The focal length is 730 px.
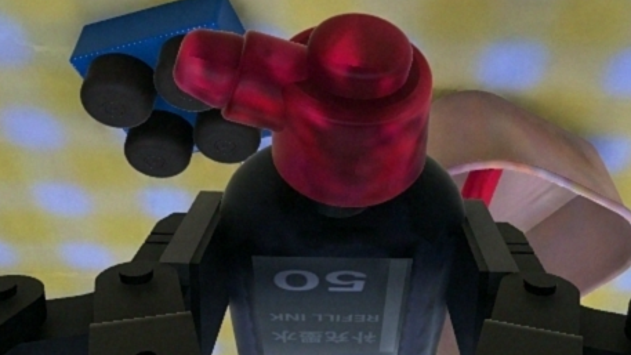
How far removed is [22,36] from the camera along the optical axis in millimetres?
312

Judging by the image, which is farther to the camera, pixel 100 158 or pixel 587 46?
pixel 100 158

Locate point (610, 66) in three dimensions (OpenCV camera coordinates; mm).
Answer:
(128, -48, 306)

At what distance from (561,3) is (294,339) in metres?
0.195

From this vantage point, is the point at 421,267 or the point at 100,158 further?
the point at 100,158

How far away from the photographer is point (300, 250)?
0.128m

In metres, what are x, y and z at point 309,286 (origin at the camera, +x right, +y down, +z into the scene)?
(-0.001, 0.020, 0.136)

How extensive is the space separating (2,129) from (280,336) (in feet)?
0.840

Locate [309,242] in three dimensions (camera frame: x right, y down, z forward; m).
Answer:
(-0.001, 0.011, 0.128)

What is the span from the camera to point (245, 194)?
0.132m

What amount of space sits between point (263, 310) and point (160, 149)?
0.174m

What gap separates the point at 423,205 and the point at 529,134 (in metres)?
0.195

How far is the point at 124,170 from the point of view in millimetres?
375

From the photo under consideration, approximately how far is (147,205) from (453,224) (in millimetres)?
288

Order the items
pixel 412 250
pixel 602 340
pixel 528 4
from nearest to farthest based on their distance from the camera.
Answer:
pixel 602 340 < pixel 412 250 < pixel 528 4

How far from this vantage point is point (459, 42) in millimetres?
301

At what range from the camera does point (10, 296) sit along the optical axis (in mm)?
106

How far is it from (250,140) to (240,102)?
18.9 cm

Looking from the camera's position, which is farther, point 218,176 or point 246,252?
point 218,176

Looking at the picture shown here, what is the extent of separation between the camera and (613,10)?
0.931 feet

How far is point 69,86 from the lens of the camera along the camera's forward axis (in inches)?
13.09

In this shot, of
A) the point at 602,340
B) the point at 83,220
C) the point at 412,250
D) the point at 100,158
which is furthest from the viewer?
the point at 83,220

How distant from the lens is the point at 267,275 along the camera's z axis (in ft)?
0.438
